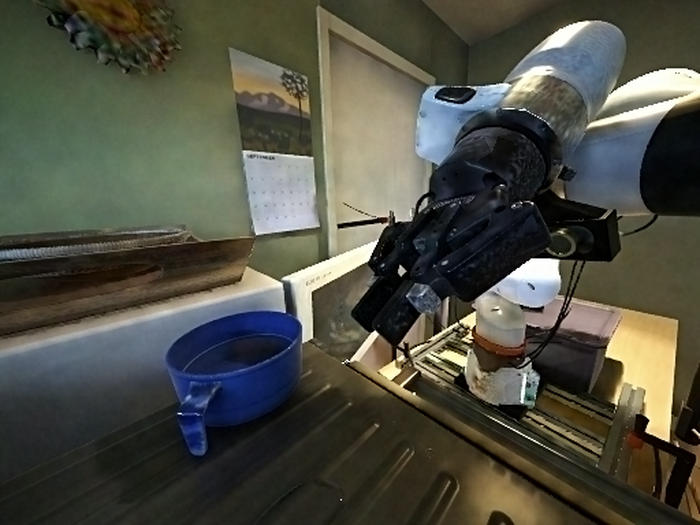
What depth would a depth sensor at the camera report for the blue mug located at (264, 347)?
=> That's 24.8cm.
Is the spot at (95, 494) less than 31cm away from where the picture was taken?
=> Yes
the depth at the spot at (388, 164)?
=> Approximately 146.4cm.
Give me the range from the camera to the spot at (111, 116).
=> Roughly 65.8cm.
